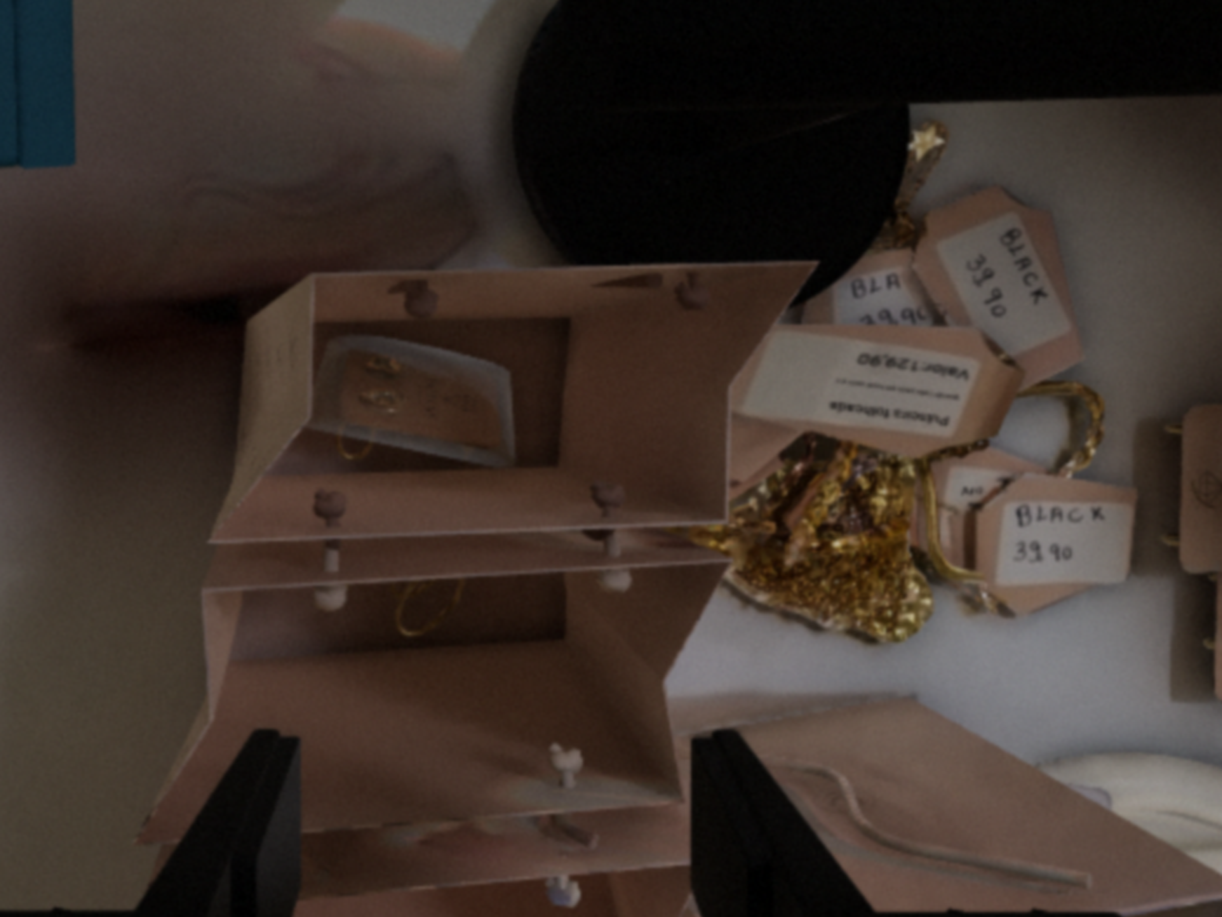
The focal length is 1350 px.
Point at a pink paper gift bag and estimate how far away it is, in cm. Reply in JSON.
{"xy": [607, 382], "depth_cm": 34.2}
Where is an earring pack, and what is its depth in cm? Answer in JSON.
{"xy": [464, 410], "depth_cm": 36.1}
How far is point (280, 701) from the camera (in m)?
0.34
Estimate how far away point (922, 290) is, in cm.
40.9
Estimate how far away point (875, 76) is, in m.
0.16
